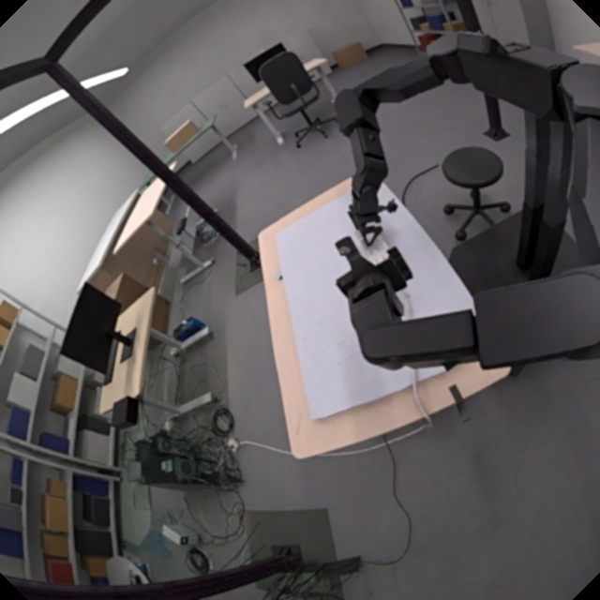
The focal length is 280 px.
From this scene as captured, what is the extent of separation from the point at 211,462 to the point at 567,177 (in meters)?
2.079

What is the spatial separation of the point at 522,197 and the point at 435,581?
6.768 feet

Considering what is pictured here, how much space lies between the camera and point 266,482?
4.156 ft

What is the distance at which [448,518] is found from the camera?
77.3cm

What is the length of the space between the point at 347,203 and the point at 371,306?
0.773 metres

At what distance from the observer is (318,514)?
1048 millimetres

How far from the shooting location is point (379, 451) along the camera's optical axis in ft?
3.577

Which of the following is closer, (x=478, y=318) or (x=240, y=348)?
(x=478, y=318)

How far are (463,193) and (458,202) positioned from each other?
8.8cm

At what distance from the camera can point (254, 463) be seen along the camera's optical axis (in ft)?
4.467

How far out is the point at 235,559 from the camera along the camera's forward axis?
1.068m

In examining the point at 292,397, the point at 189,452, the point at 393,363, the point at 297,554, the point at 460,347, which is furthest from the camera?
the point at 189,452

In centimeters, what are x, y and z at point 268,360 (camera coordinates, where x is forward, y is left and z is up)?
(168.0, 19.3, -37.1)

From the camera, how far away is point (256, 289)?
2076 millimetres

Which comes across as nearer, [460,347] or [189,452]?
[460,347]

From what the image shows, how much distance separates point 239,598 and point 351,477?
1.072 m

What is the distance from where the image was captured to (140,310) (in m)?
1.733

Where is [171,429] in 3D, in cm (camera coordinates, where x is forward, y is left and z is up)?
(181.0, 98.0, -98.7)

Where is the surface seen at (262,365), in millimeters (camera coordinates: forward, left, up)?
(1688, 235, -404)

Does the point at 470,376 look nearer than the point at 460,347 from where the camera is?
No

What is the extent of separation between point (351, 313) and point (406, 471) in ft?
3.225

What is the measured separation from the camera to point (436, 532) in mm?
765

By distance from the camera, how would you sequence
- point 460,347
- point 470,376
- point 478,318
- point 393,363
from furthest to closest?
point 470,376, point 393,363, point 460,347, point 478,318
